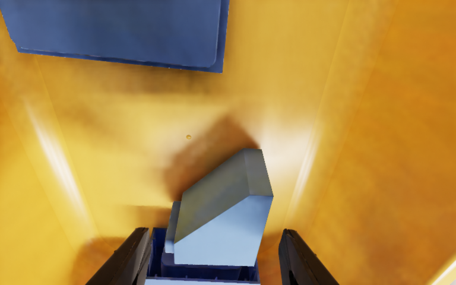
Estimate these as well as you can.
How far apart are the jaw tips and the blue wedge-shaped toy brick at x=221, y=200? Answer in cm. Use a full sentence.
The distance from the fingertips to the blue wedge-shaped toy brick at x=221, y=200 is 1.6 cm.

Find the left/right offset of the spot at x=331, y=240 relative to the tips of the gripper. Answer in cm. Use a full sentence.
The horizontal offset in the image from the tool tip to the spot at x=331, y=240 is 5.7 cm to the right.

how far ahead of the gripper tips is the spot at x=51, y=186 along its axis
Answer in cm. Use a full sentence.
The axial distance from the jaws to the spot at x=51, y=186 is 3.0 cm.

